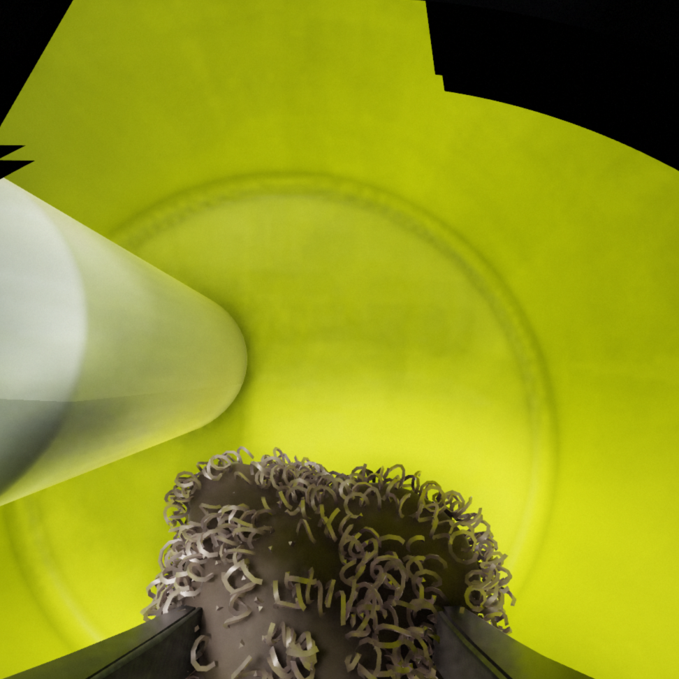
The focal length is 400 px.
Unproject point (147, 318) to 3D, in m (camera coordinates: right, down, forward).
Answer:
(-0.039, -0.004, 0.081)

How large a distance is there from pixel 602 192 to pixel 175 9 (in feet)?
0.386

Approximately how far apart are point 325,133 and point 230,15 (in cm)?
4.9

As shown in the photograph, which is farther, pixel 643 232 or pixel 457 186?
pixel 457 186

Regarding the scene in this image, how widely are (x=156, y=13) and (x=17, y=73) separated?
0.374 ft

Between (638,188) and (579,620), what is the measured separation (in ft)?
0.429

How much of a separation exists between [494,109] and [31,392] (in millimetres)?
122

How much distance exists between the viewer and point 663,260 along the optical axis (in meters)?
0.099

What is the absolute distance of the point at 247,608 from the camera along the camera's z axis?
7.2cm

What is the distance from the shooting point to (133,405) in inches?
3.14

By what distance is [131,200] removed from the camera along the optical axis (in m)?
0.159

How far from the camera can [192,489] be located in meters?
0.101

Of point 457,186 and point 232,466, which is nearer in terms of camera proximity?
point 232,466

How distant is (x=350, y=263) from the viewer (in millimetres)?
175

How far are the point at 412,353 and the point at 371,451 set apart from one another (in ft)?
0.148

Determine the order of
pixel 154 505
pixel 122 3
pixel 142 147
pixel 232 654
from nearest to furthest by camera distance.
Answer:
pixel 232 654, pixel 122 3, pixel 142 147, pixel 154 505

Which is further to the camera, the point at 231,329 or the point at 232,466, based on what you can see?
the point at 231,329

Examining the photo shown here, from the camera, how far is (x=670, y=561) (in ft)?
0.349

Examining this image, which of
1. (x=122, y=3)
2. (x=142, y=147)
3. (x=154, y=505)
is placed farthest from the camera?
(x=154, y=505)

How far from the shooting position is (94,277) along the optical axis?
0.066 m

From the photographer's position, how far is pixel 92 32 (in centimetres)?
9.9

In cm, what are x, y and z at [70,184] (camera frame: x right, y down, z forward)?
(-9.1, -5.2, 13.6)

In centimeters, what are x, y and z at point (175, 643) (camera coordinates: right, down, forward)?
(-2.6, 4.8, 6.3)
